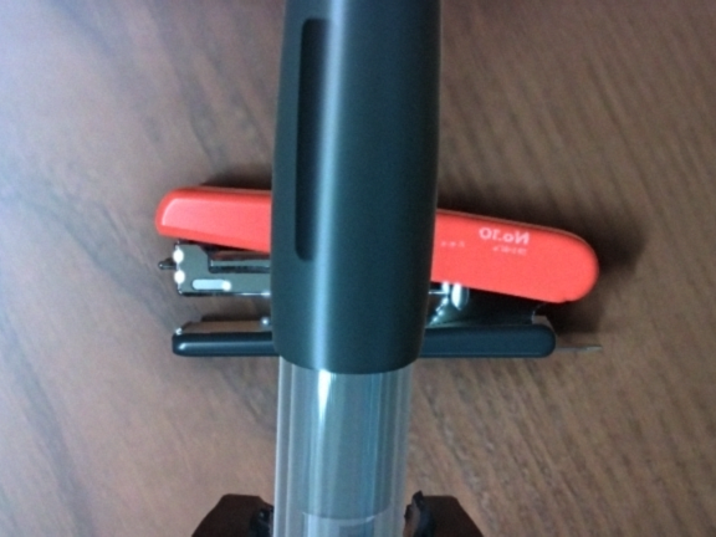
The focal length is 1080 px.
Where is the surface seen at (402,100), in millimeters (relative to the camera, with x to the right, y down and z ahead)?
(3, -11, 72)

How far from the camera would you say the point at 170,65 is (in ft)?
0.880

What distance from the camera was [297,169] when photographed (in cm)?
7.3

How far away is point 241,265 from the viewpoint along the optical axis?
0.257m

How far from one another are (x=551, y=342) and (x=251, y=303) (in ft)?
0.251

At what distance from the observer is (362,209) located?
7.2 cm

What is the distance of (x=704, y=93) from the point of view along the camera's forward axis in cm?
26.0

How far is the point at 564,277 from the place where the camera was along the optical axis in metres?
0.245

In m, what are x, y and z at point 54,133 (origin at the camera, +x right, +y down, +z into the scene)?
(-0.077, -0.034, 0.272)

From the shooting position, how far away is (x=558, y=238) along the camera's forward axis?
0.245m

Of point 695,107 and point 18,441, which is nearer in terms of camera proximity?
point 695,107

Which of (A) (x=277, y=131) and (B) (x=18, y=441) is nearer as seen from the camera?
(A) (x=277, y=131)

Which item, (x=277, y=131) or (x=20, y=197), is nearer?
(x=277, y=131)

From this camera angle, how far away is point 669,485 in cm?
27.4

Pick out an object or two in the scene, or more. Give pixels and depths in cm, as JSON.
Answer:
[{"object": "pen", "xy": [366, 310], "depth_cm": 7.4}]

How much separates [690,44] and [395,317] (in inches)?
8.18

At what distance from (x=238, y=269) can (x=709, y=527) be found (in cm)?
13.6

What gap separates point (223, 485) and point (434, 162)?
22.0cm
